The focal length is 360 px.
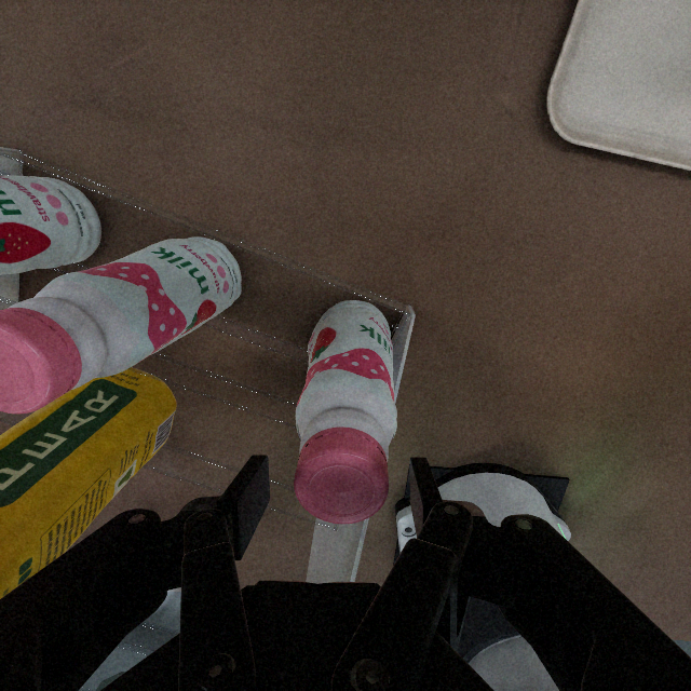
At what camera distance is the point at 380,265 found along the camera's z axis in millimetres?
311

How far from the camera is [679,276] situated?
0.994 ft

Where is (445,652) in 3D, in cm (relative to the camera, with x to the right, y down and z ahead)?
(1.9, 5.7, 6.7)

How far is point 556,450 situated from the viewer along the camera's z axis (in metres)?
0.373

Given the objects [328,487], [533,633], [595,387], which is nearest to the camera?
[533,633]

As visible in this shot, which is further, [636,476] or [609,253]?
[636,476]

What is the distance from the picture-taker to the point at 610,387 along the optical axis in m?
0.343

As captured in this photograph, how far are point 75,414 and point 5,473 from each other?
4.5 cm

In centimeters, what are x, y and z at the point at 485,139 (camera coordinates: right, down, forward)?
(10.7, -15.7, 27.3)

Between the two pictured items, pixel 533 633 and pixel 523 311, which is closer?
pixel 533 633

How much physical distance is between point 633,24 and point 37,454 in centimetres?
44.0

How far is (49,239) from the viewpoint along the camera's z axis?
0.832ft

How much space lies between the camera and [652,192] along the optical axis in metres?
0.281

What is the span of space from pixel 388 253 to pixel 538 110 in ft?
0.487

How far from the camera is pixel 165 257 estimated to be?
229 mm

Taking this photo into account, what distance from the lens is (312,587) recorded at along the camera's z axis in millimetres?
82

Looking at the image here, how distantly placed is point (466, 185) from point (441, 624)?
11.39 inches
